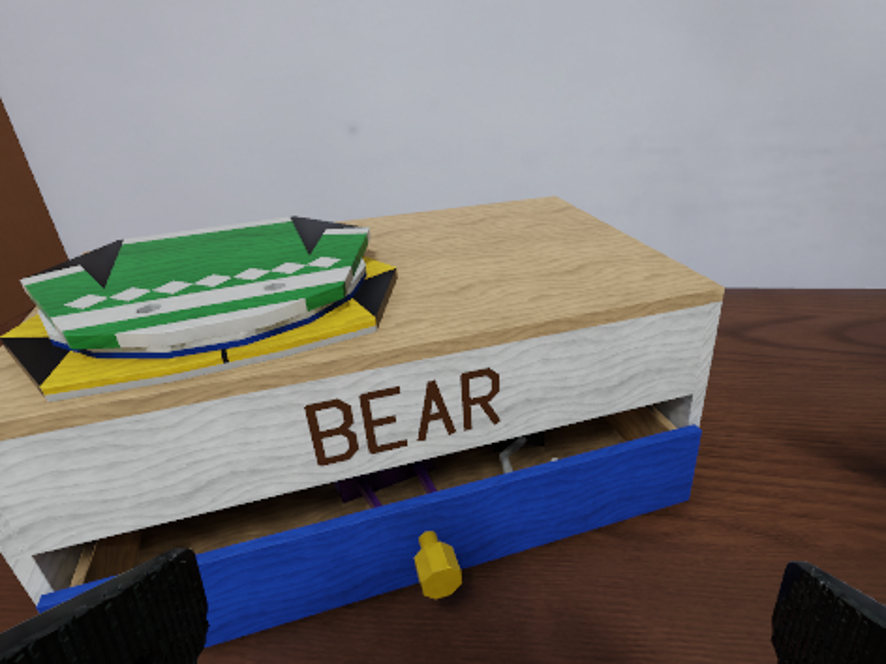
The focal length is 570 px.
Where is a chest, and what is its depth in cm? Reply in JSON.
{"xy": [440, 353], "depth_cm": 23.7}
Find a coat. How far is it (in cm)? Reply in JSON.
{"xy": [64, 376], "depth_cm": 20.4}
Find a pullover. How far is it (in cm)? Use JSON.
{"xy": [117, 310], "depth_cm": 22.4}
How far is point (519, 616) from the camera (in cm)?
27.5
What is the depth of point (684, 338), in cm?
28.0
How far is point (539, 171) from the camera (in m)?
0.570
